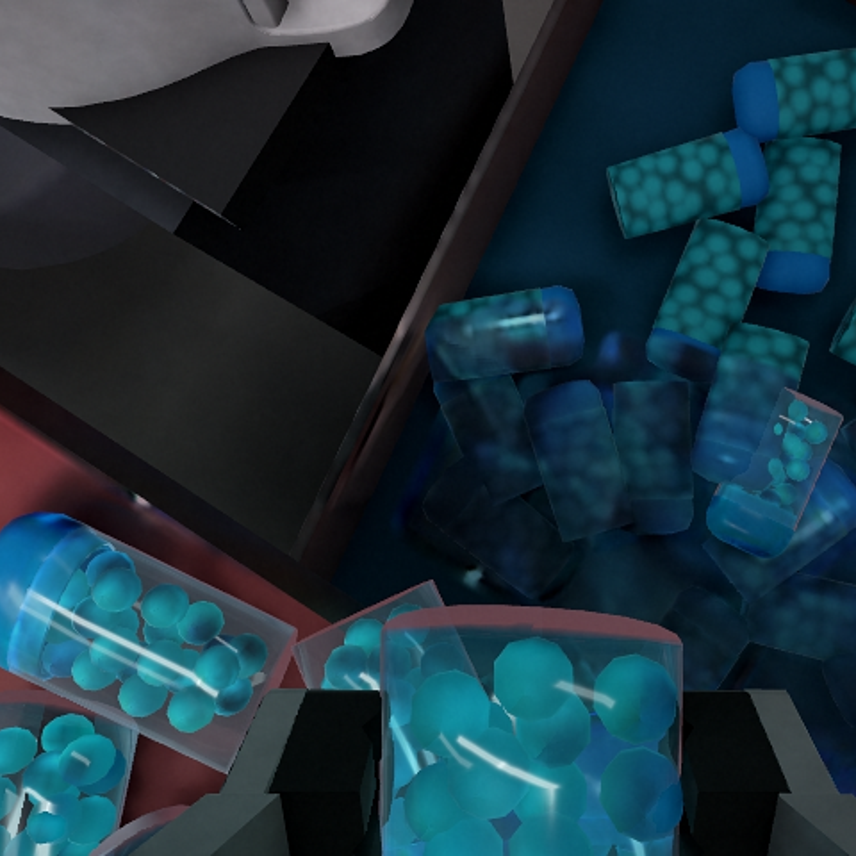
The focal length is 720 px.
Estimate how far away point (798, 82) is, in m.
0.317
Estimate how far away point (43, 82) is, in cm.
16.4
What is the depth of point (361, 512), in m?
0.357
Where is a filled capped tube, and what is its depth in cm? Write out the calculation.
Pixel: (184, 680)
Edges: (114, 720), (184, 572)
Size in pixels = √((184 − 114)² + (720 − 572)²) = 164 px
Real size ≈ 3.4 cm
Distance from the camera = focal length × real size / size in pixels = 720 × 3.4 / 164 = 14.9 cm
